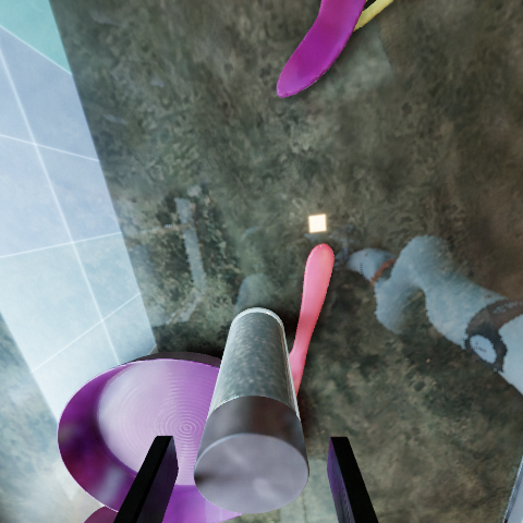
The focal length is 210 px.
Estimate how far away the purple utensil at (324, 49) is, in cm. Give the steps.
Real size ~ 2.0 cm
Opposite edges: (304, 38), (337, 57)
Apparent size = sqrt((337 - 304)**2 + (57 - 38)**2) = 38 px
Depth = focal length * real size / apparent size = 210 * 2.0 / 38 = 11.1 cm
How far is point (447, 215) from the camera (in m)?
0.144
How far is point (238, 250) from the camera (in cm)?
14.7
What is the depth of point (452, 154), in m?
0.134
